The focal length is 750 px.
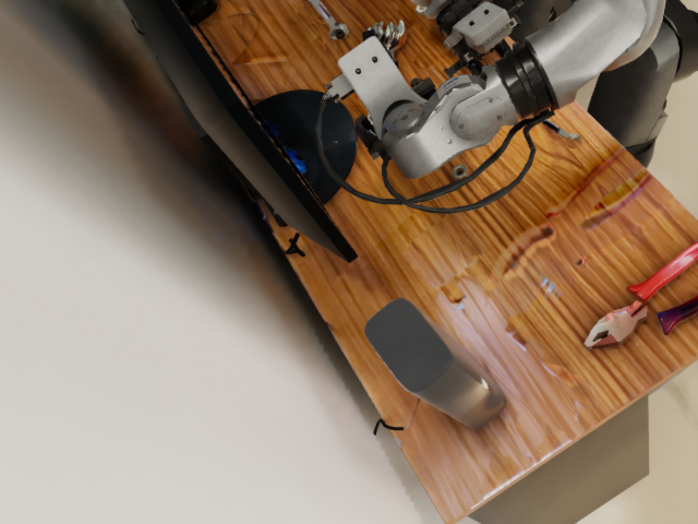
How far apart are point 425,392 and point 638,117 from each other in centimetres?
59.4

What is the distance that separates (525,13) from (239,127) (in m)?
0.689

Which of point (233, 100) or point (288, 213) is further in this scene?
point (288, 213)

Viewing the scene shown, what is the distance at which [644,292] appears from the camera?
2.445 feet

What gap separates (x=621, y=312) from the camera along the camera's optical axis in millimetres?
746

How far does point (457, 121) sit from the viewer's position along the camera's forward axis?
2.167ft

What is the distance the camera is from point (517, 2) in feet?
2.661

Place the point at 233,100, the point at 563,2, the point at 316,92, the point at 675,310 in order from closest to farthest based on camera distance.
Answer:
the point at 233,100 < the point at 675,310 < the point at 316,92 < the point at 563,2

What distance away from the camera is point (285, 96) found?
102.3 cm

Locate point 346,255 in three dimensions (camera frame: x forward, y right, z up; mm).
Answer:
(799, -3, 6)

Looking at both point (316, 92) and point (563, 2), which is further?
point (563, 2)

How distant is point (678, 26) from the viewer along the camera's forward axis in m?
0.959

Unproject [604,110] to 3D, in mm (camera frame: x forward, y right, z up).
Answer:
(1044, 357, 211)

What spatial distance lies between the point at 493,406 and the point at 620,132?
50.3cm

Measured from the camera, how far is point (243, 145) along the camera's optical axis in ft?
2.065

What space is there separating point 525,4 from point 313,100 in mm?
370

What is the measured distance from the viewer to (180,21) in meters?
0.632
